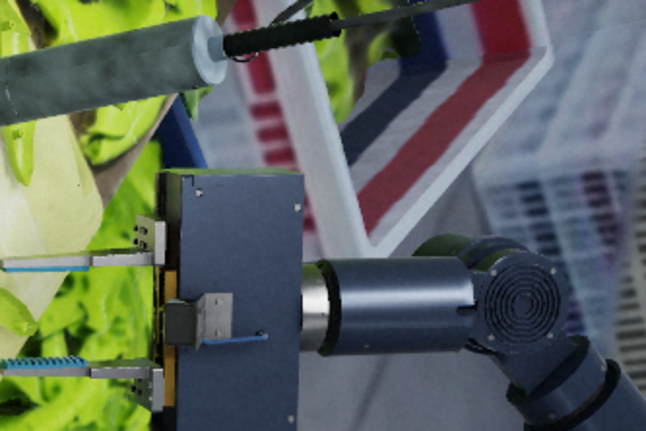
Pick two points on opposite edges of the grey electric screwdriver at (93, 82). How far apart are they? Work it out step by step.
Actual size ≈ 3.3 cm
Opposite edges: (85, 38), (99, 108)
Apparent size = √((99 − 85)² + (108 − 38)²) = 71 px
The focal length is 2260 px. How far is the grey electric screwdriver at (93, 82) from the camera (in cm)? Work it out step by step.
Distance = focal length × actual size ÷ apparent size = 2260 × 3.3 ÷ 71 = 105.0 cm
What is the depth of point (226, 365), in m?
1.290
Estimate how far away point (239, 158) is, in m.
2.650
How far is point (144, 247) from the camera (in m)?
1.281
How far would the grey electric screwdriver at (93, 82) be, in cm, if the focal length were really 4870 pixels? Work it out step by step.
Distance = focal length × actual size ÷ apparent size = 4870 × 3.3 ÷ 71 = 226.4 cm
